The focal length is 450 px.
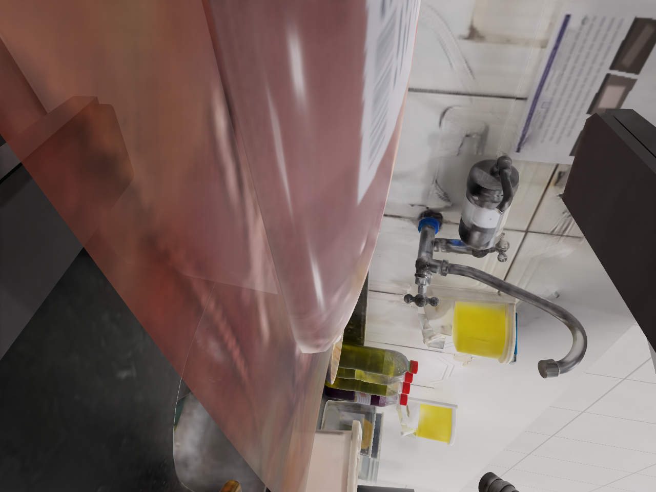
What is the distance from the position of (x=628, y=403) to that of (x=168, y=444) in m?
1.23

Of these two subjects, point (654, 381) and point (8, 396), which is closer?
point (8, 396)

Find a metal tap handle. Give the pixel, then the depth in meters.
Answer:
[408,298], 0.706 meters

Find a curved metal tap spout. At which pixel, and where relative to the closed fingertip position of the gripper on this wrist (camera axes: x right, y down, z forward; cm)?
(578,337), offset (32.3, 13.6, 50.9)

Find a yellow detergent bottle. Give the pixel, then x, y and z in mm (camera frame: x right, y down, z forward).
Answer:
(394, 362), at (156, 271, 1056)

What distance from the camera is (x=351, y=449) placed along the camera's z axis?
0.78m

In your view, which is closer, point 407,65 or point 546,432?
point 407,65

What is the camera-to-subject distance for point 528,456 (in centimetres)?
165.4

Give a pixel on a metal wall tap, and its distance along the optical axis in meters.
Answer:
(425, 227), 0.747 meters

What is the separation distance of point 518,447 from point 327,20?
1.83 m

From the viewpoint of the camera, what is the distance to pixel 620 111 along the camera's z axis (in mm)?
71

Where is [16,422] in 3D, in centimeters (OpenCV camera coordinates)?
(-13.1, 7.4, 19.0)

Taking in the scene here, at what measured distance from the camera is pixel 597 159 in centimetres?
6.9

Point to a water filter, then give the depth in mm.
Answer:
(491, 205), 603 mm

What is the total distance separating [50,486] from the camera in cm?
21.5

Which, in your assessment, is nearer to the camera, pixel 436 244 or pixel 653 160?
pixel 653 160

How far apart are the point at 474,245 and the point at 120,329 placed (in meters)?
0.54

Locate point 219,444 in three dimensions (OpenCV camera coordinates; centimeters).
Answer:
(-19.6, 36.0, 81.8)

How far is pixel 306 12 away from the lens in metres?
0.06

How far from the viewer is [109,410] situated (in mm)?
255

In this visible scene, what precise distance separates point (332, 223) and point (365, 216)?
22 millimetres

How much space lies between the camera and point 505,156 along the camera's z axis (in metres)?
0.57
